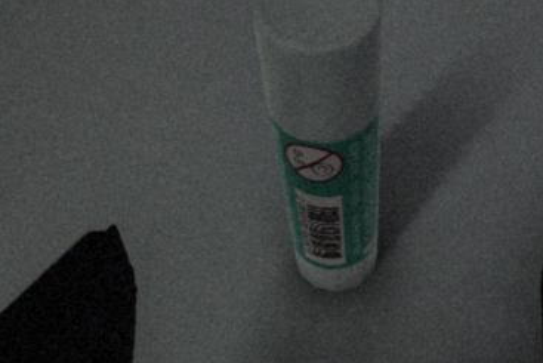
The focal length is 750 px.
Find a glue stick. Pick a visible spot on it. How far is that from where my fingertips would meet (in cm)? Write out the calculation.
Where the fingertips would meet: at (337, 259), depth ≈ 10.9 cm
Glue stick: at (326, 85), depth ≈ 11.0 cm
Forward = object depth − fingertip depth = 11.0 − 10.9 = 0.1 cm
Right of the fingertips ≈ -0.2 cm
Down from the fingertips ≈ -2.6 cm
Straight-line distance = √(forward² + right² + down²) = √(0.1² + (-0.2)² + (-2.6)²) = 2.6 cm
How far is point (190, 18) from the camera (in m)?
0.219
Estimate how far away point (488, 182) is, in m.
0.189
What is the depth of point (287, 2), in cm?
10.9
